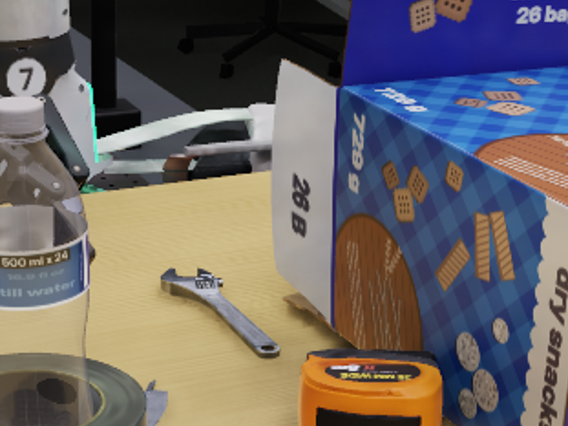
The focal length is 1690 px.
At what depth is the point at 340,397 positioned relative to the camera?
2.964ft

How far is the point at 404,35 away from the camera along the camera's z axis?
1.022 metres

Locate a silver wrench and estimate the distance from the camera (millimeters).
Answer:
[258, 339], 1075 millimeters

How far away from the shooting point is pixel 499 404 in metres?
0.923

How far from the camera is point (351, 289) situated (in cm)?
104.4

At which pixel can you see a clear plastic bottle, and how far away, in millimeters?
(17, 200), 822 millimeters

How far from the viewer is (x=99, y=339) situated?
42.64 inches

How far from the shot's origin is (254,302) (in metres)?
1.147

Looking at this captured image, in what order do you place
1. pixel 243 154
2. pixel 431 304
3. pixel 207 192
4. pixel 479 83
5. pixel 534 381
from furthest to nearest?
1. pixel 243 154
2. pixel 207 192
3. pixel 479 83
4. pixel 431 304
5. pixel 534 381

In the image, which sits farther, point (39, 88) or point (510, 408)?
point (39, 88)

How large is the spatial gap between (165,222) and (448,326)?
0.389m

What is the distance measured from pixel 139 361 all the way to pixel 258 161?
0.574m

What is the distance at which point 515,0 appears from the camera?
1061mm

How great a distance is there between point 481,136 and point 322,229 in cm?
15.7

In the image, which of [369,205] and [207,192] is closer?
[369,205]

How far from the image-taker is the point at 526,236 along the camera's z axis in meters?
0.877

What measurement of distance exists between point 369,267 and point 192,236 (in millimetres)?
274

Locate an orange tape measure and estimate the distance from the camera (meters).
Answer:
(393, 408), 0.900 meters

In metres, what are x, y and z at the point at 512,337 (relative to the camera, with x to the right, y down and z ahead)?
(0.122, 0.066, 0.903)

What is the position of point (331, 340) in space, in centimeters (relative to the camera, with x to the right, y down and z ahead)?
(3.1, 8.3, 109.0)
